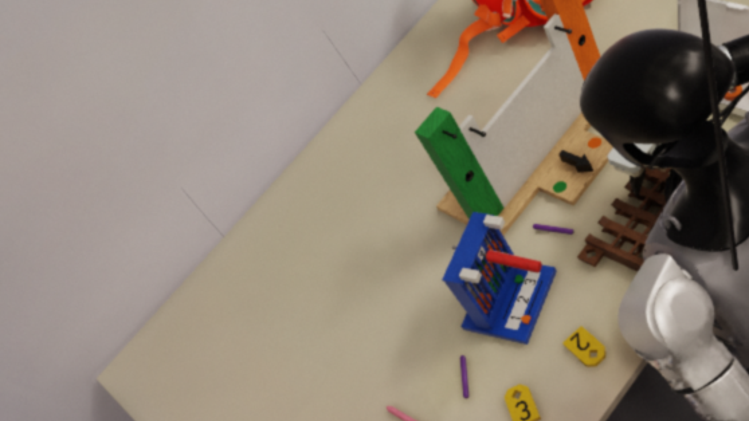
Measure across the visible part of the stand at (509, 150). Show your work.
True size ≈ 35.4 cm
Edge pixels: (452, 217), (598, 48)
Size in pixels = √((598 - 452)² + (217 - 48)²) = 223 px
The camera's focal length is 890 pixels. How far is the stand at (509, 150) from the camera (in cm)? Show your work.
Distance from the camera = focal length × true size / size in pixels = 890 × 35.4 / 223 = 141.3 cm
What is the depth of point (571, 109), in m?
1.420
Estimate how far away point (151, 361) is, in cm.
151.9
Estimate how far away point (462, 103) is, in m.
1.585
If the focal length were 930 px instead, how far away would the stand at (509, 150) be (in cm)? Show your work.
Distance from the camera = focal length × true size / size in pixels = 930 × 35.4 / 223 = 147.6 cm
